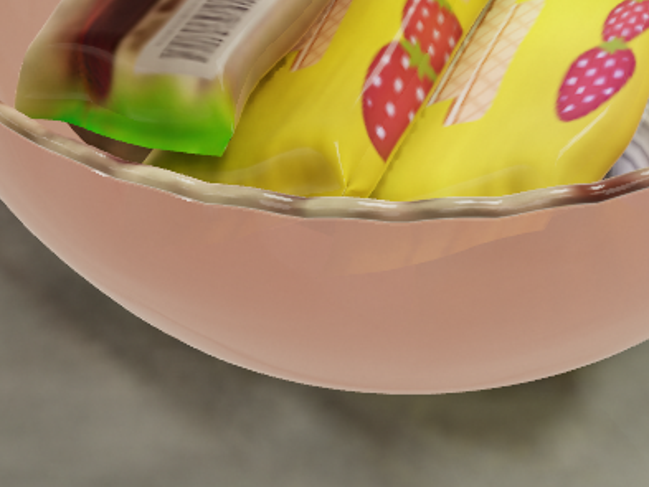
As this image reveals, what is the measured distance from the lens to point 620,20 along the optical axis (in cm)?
29.7

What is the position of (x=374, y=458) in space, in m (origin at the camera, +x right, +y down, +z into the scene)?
(0.010, 0.043, 0.298)

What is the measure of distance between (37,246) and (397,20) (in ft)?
0.318

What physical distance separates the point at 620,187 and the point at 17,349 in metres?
0.147

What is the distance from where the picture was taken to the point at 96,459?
0.299 meters

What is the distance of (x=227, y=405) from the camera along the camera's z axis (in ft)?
1.008

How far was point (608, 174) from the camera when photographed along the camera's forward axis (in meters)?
0.286

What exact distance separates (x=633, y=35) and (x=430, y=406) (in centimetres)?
8.4

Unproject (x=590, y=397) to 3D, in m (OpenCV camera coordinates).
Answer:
(0.054, 0.031, 0.306)

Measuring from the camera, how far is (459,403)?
306 mm

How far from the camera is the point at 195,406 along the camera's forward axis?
308 millimetres

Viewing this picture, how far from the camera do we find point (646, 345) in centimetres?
31.4

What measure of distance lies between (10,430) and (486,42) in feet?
0.417

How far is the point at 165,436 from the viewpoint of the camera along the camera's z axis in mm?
303

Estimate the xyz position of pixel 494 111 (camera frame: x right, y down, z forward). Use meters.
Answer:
(0.033, -0.026, 0.293)

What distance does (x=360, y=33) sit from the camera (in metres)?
0.309

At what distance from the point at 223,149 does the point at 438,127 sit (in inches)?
1.72

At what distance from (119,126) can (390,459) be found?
0.283 feet
